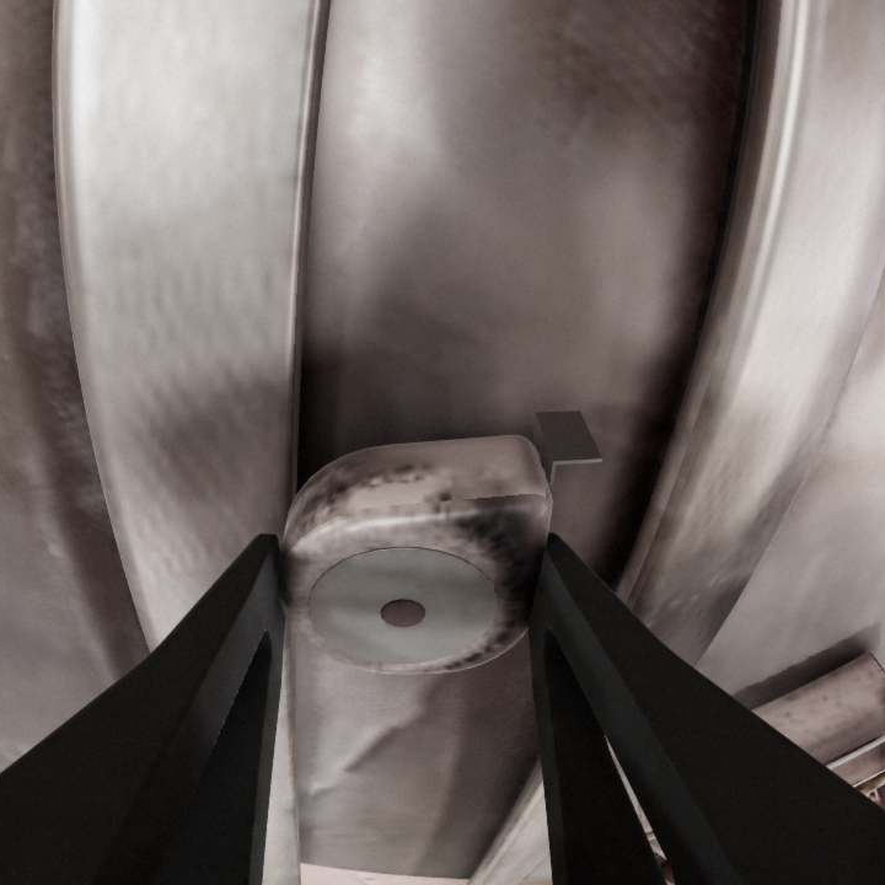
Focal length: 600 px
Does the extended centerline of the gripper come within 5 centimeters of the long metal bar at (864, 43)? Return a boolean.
False
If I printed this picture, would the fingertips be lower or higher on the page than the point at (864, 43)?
Lower
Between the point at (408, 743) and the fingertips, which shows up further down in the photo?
The point at (408, 743)
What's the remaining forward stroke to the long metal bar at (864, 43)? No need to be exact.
0.01 meters
